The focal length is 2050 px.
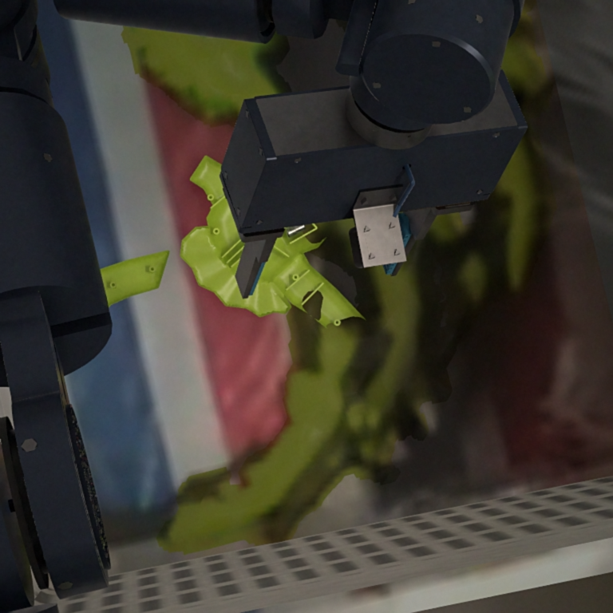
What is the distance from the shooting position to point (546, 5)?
175.9 cm

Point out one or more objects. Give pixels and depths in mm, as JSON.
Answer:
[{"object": "lime-green plastic shell", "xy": [128, 271], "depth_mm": 1735}]

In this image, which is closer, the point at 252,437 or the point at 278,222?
the point at 278,222

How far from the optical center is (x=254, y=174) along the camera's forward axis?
3.710 ft

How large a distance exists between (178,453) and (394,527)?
19.9 centimetres

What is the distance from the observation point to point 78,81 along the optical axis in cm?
174.8

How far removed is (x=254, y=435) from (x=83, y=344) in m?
0.746

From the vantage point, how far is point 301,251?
174.2 cm

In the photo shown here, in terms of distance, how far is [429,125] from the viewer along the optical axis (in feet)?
3.669

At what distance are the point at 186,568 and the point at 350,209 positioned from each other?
0.557 m

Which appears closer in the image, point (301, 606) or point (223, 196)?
point (301, 606)

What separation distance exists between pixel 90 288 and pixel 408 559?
20.93 inches

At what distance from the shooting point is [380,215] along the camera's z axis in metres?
1.185

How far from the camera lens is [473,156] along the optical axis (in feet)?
3.853

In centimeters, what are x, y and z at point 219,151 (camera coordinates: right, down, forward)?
(-7.5, -13.3, 175.2)

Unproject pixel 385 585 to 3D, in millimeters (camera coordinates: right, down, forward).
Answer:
(51, 182, 1335)

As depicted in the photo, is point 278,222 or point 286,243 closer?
point 278,222

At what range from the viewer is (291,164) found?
1.121 metres
